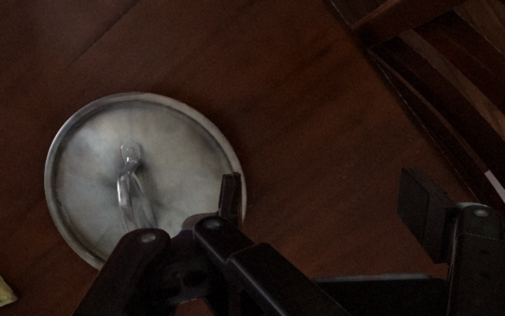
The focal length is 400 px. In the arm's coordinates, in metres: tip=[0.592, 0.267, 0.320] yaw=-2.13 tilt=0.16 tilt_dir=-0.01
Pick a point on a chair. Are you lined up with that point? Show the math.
Chair: at (484, 58)
Going straight down, the gripper lands at: (294, 114)
Offset right in the image ≈ 0.145 m
Offset up in the image ≈ 0.048 m
Image right, in the arm's axes = (cos(yaw), sin(yaw)) = (cos(-2.13), sin(-2.13)) = (-0.531, -0.848)
Image up, in the arm's axes = (-sin(yaw), cos(yaw)) = (0.848, -0.531)
Move = offset right × image right + offset up × image up = 0.145 × (-0.531, -0.848) + 0.048 × (0.848, -0.531) = (-0.036, -0.148) m
Target = tip + move = (0.592, 0.267) + (-0.036, -0.148) = (0.556, 0.119) m
Length of the move = √((-0.036)² + (-0.148)²) = 0.152 m
Lined up (within 0.02 m)? 0.152 ≥ 0.02, so no
